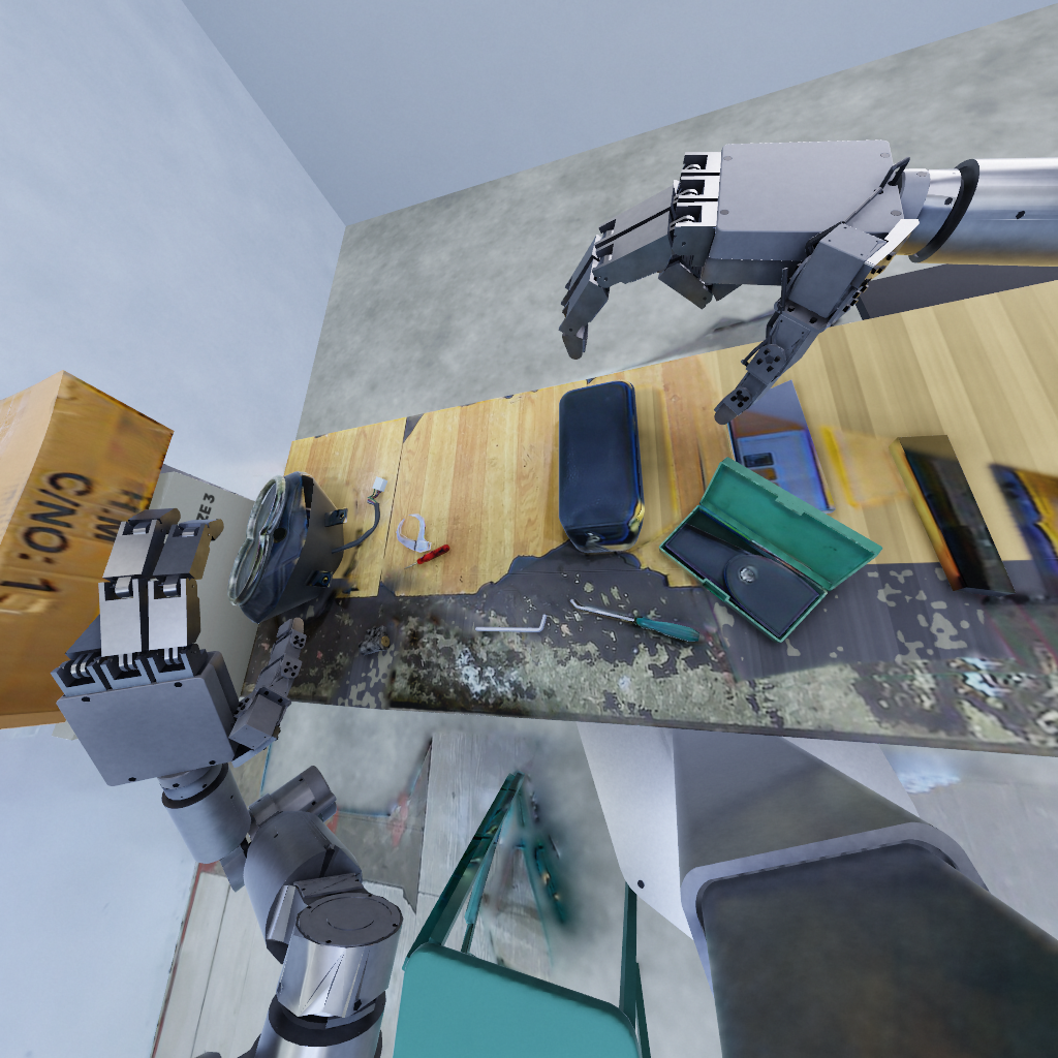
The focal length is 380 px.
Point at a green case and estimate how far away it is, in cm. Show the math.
Location: (810, 540)
Opposite edges: (728, 606), (804, 501)
Apparent size = sqrt((804 - 728)^2 + (606 - 501)^2) = 130 px
Real size: about 12.3 cm
Depth = focal length * real size / apparent size = 380 * 12.3 / 130 = 36.0 cm
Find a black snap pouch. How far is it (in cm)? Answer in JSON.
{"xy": [776, 610], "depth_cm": 37.3}
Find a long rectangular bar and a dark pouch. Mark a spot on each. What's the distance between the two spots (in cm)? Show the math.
Long rectangular bar: pixel (954, 514), depth: about 34.9 cm
Dark pouch: pixel (592, 465), depth: about 45.1 cm
Gap across the image: about 32.2 cm
Depth gap = 45.1 - 34.9 = 10.2 cm
Total distance = sqrt(gap across the image^2 + depth gap^2) = sqrt(32.2^2 + 10.2^2) = 33.8 cm
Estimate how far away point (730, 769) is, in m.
0.374
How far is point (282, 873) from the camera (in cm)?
31.3
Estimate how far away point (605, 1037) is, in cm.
51.5
